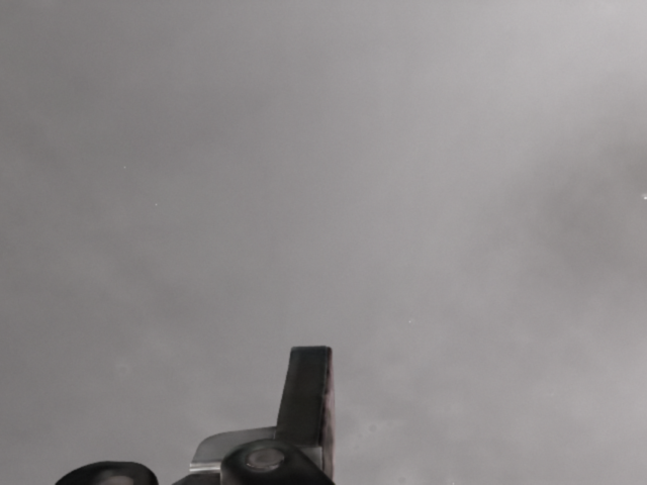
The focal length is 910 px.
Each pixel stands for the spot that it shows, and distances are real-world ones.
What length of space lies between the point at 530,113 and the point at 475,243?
0.165ft

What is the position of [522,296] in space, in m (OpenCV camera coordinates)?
(0.074, 0.020, 0.337)

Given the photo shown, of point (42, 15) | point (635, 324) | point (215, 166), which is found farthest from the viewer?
point (635, 324)

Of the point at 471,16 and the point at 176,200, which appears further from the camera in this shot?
the point at 176,200

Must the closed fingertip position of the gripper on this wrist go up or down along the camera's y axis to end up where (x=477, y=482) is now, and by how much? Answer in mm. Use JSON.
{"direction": "down", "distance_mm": 72}

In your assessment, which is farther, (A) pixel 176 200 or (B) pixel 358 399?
(B) pixel 358 399

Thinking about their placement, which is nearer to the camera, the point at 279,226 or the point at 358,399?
the point at 279,226

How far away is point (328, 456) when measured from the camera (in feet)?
0.440

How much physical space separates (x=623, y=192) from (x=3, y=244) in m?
0.220

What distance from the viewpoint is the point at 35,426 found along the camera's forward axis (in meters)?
0.352

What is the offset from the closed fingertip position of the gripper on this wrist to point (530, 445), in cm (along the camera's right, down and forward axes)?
(4.9, 5.6, 19.5)

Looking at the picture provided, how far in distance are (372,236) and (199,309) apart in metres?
0.069

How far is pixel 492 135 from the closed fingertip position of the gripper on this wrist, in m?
0.157

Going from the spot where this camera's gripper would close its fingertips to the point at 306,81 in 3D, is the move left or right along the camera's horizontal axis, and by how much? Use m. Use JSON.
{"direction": "left", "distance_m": 0.040}

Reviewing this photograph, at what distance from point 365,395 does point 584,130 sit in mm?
129

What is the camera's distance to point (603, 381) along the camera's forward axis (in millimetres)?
353

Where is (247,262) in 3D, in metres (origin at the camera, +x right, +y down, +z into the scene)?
(-0.027, 0.007, 0.327)

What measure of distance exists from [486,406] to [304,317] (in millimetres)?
82

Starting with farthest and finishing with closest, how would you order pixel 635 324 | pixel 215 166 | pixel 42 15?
pixel 635 324, pixel 215 166, pixel 42 15

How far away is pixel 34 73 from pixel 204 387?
5.15 inches

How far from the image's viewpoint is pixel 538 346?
0.346 m

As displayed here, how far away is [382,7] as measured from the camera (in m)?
0.292

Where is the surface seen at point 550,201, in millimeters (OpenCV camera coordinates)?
(81, -15, 322)

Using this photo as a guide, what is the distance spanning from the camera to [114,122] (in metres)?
0.304

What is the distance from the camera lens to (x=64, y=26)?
291 mm

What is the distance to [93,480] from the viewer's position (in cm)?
11.4

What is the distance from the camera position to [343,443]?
36.0cm
